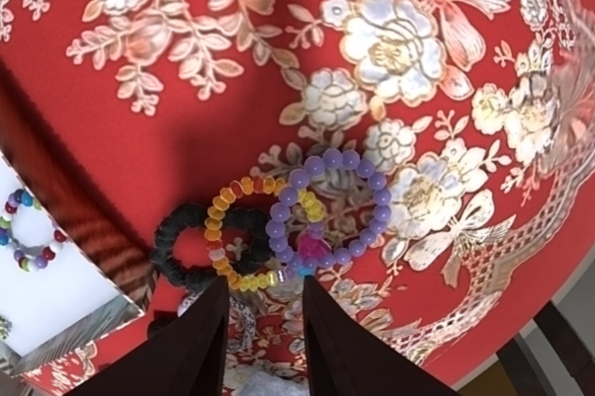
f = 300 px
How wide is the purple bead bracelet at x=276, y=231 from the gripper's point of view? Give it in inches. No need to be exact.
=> 3
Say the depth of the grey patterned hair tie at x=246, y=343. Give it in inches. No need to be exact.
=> 8
